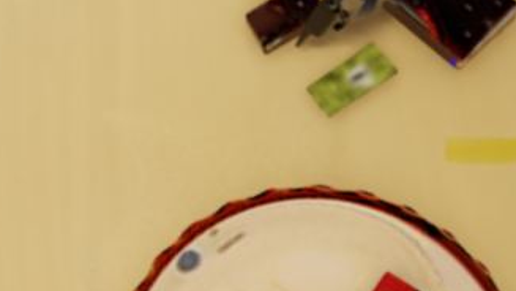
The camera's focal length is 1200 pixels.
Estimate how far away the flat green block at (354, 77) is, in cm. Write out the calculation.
Actual size ≈ 5.1 cm
Opposite edges: (317, 102), (385, 57)
Size in pixels = √((385 − 317)² + (102 − 57)²) = 82 px
Distance = focal length × actual size ÷ size in pixels = 1200 × 5.1 ÷ 82 = 74.6 cm
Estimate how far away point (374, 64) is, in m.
0.74
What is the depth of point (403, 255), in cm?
67.6
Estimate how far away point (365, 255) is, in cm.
68.3
